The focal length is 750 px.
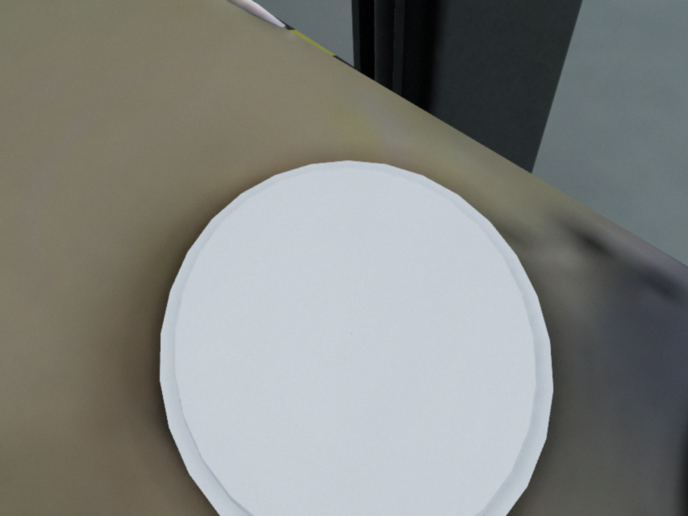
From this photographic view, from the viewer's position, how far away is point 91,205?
0.175 metres

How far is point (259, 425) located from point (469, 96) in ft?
1.215

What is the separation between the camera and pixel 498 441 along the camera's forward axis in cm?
13.2

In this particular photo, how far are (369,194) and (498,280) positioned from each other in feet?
0.111

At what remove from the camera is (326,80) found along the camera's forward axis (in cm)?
19.2

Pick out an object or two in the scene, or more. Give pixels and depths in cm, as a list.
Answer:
- disc (352, 380): 14.0 cm

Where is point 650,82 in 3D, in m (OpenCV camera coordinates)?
(0.482, -0.276, 1.168)

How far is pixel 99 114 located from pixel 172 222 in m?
0.040

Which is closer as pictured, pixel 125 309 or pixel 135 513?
pixel 135 513

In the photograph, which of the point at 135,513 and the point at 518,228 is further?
the point at 518,228

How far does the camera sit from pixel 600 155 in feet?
3.605

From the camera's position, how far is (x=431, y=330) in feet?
0.472

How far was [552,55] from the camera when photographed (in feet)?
1.535

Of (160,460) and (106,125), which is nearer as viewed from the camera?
(160,460)

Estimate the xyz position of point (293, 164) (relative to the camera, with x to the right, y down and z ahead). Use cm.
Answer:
(-1.2, -2.3, 17.9)

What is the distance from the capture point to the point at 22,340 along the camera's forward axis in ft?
0.520

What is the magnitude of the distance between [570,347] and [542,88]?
14.75 inches

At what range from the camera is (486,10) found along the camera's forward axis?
41.2cm
